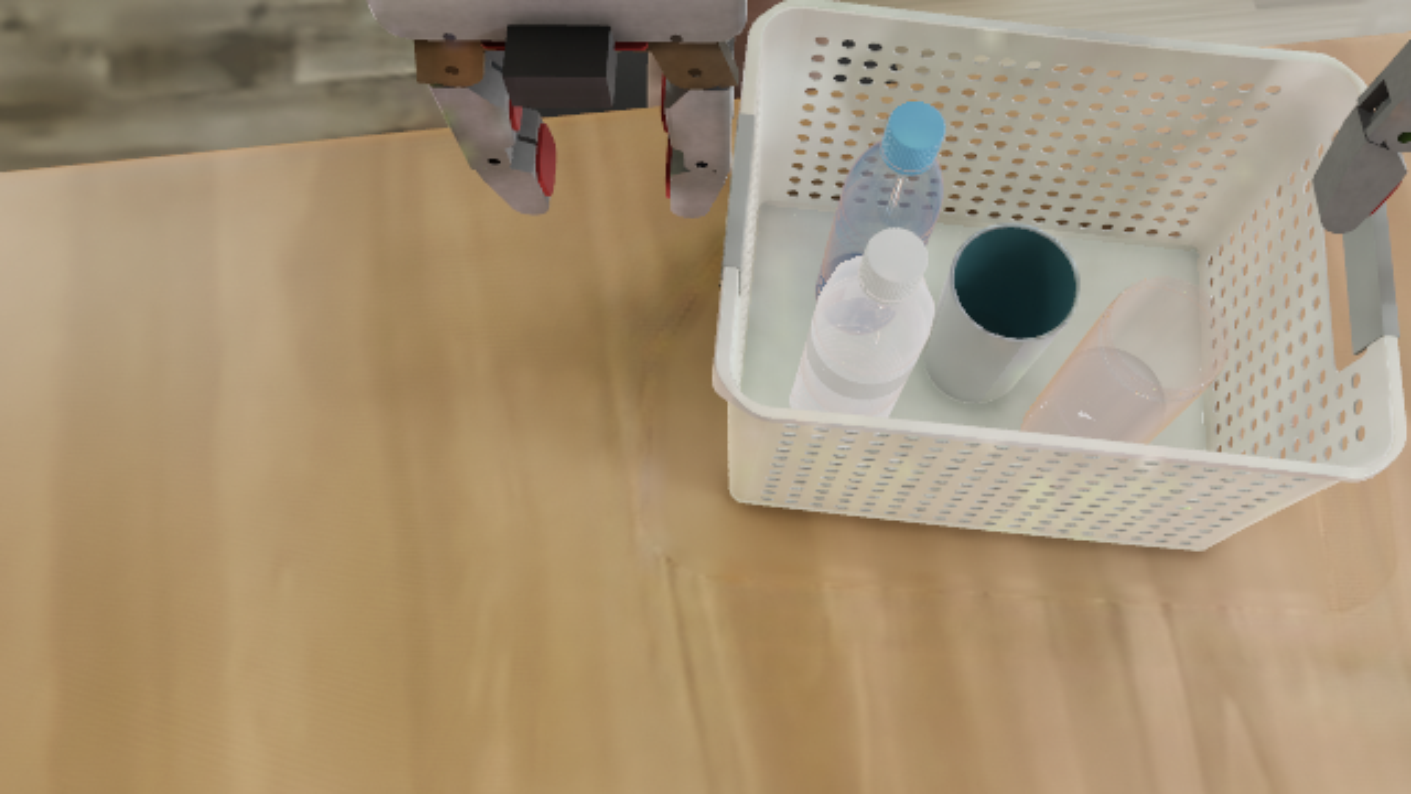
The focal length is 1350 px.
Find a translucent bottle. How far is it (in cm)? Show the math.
Pixel: (867, 369)
Opposite edges: (809, 327), (917, 359)
Apparent size = √((917 - 809)² + (359 - 327)²) = 113 px
True size ≈ 6.4 cm
Depth = focal length · true size / apparent size = 1350 · 6.4 / 113 = 76.5 cm
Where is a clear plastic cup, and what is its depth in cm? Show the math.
Pixel: (1145, 349)
Opposite edges: (1082, 337), (1181, 414)
Apparent size = √((1181 - 1082)² + (414 - 337)²) = 125 px
True size ≈ 6.8 cm
Depth = focal length · true size / apparent size = 1350 · 6.8 / 125 = 73.4 cm
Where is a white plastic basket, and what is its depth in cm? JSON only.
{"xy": [781, 237], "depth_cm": 94.0}
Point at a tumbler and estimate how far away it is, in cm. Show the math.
Pixel: (968, 338)
Opposite edges: (948, 273), (1042, 351)
Apparent size = √((1042 - 948)² + (351 - 273)²) = 122 px
True size ≈ 7.6 cm
Depth = focal length · true size / apparent size = 1350 · 7.6 / 122 = 84.1 cm
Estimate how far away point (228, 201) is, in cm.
93.7
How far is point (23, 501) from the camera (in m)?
0.856
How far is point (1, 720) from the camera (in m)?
0.807
